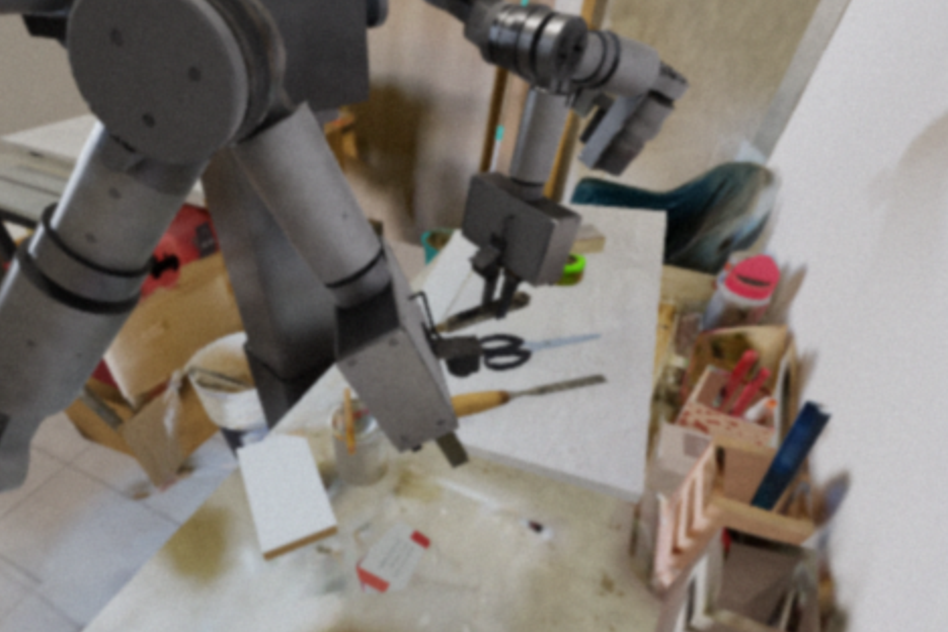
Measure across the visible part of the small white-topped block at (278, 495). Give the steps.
Real span ≈ 8.7 cm
Edges: (249, 505), (322, 481)
Span in pixels = √((322 - 249)² + (505 - 481)²) = 77 px
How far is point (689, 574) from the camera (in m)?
0.445
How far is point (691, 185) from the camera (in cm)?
131.1
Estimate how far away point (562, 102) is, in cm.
48.1
